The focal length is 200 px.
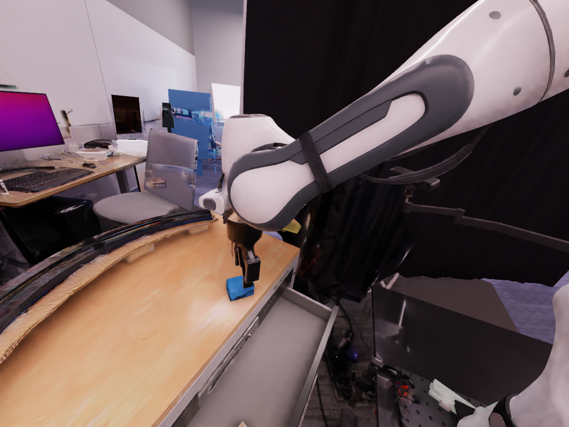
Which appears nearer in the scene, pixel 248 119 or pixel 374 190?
pixel 248 119

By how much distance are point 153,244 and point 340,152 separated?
633 mm

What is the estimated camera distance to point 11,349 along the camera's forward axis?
30.7 cm

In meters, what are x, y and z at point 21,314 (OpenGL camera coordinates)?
(-0.456, -0.176, -0.349)

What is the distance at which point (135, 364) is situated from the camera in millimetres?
355

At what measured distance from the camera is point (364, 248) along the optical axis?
149.5 centimetres

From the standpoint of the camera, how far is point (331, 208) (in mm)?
1299

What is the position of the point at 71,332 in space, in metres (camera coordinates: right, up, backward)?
(-0.409, -0.228, -0.387)

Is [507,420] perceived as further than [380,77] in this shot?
No

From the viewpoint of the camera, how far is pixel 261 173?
0.213m

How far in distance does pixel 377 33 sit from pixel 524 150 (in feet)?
4.224

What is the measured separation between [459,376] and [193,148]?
1749 millimetres

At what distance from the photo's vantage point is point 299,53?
86.4 centimetres

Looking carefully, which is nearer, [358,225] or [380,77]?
[380,77]

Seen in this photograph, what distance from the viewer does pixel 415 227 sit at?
4.910 ft

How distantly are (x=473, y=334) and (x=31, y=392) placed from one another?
107.5cm

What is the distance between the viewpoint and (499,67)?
0.518ft
